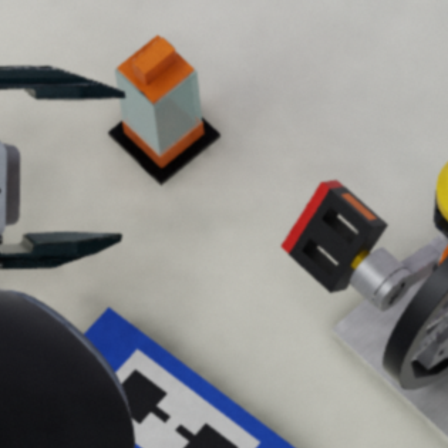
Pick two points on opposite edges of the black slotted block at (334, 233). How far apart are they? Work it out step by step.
Actual size ~ 4.9 cm
Endpoints: (308, 273), (358, 198)
Size in the image = sqrt((358 - 308)**2 + (273 - 198)**2) = 90 px
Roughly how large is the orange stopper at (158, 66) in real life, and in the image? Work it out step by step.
Actual size ~ 3.1 cm
Endpoints: (134, 86), (176, 52)
Size in the image = sqrt((176 - 134)**2 + (86 - 52)**2) = 54 px
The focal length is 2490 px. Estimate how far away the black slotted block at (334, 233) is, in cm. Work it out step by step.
Distance = focal length * actual size / size in the image = 2490 * 4.9 / 90 = 135.6 cm
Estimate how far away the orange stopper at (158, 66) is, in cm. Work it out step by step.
Distance = focal length * actual size / size in the image = 2490 * 3.1 / 54 = 142.9 cm
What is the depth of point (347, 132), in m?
1.486
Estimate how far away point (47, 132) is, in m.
1.503
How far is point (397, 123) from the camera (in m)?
1.486
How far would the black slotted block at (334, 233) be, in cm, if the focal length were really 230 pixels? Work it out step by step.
Distance = focal length * actual size / size in the image = 230 * 4.9 / 90 = 12.5 cm
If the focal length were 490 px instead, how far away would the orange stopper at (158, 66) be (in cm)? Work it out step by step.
Distance = focal length * actual size / size in the image = 490 * 3.1 / 54 = 28.1 cm
